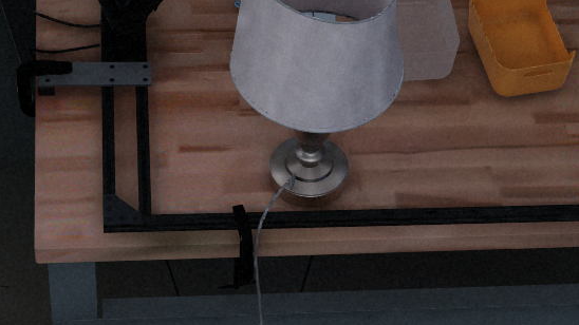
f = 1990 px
Checking: how far is the surface at (408, 142) from my camera right now, in m? No need to be exact. Leave out the unit.
=> 3.3
Is the surface at (478, 38) at less than 2 metres from the camera? (yes/no)
=> no
What's the z-distance of the orange bin seen at (540, 64) from the camera, in m? No need to be exact. Leave out the unit.
=> 3.4
